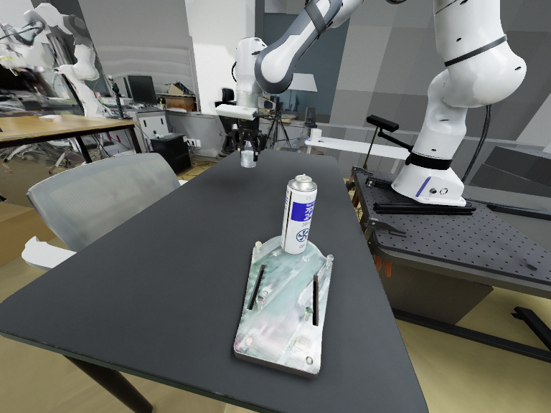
the spot at [63, 326] depth (from camera)	287 millimetres
camera range to the spot at [295, 386]	245 millimetres
lens-to-spot at [212, 269] distance	399 millimetres
